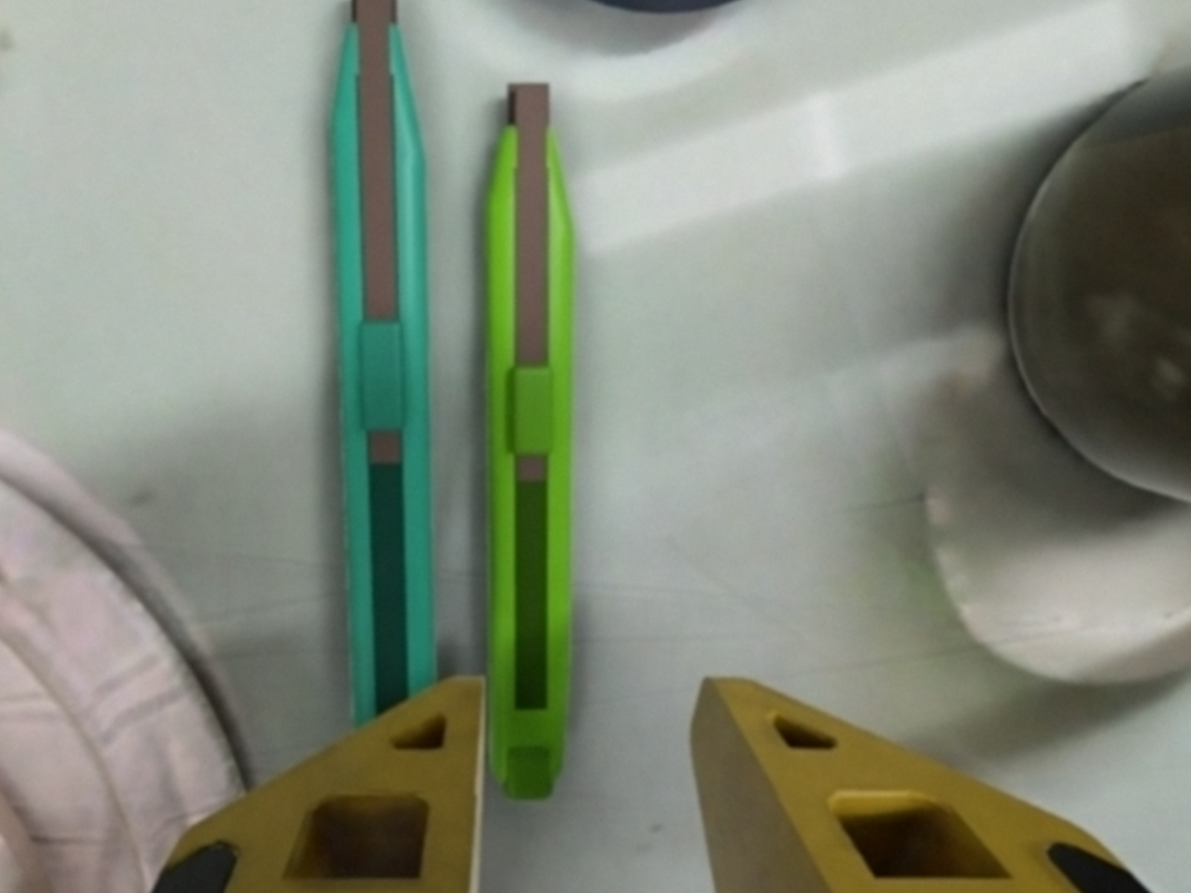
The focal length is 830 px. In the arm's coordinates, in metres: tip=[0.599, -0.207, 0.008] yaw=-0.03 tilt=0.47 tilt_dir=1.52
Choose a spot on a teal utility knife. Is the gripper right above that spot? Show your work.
Teal utility knife: pixel (398, 629)
Where the gripper would land: (562, 609)
Gap right in the image ≈ -0.026 m
Gap up in the image ≈ -0.003 m
Image right, in the arm's axes = (cos(yaw), sin(yaw)) = (cos(-0.03), sin(-0.03)) = (1.000, -0.030)
Image up, in the arm's axes = (-sin(yaw), cos(yaw)) = (0.030, 1.000)
Move = gap right × image right + gap up × image up = -0.026 × (1.000, -0.030) + (-0.003) × (0.030, 1.000) = (-0.026, -0.002) m
Target = tip + move = (0.599, -0.207) + (-0.026, -0.002) = (0.573, -0.209) m
Distance to move = √((-0.026)² + (-0.002)²) = 0.026 m
Lined up (within 0.02 m)? 0.026 ≥ 0.02, so no
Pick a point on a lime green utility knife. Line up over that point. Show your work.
Lime green utility knife: pixel (517, 392)
Where the gripper would land: (562, 609)
Gap right in the image ≈ -0.008 m
Gap up in the image ≈ 0.035 m
Image right, in the arm's axes = (cos(yaw), sin(yaw)) = (cos(-0.03), sin(-0.03)) = (1.000, -0.030)
Image up, in the arm's axes = (-sin(yaw), cos(yaw)) = (0.030, 1.000)
Move = gap right × image right + gap up × image up = -0.008 × (1.000, -0.030) + 0.035 × (0.030, 1.000) = (-0.007, 0.035) m
Target = tip + move = (0.599, -0.207) + (-0.007, 0.035) = (0.592, -0.172) m
Distance to move = √((-0.007)² + 0.035²) = 0.036 m
Lined up before moving (within 0.02 m)? 0.036 ≥ 0.02, so no
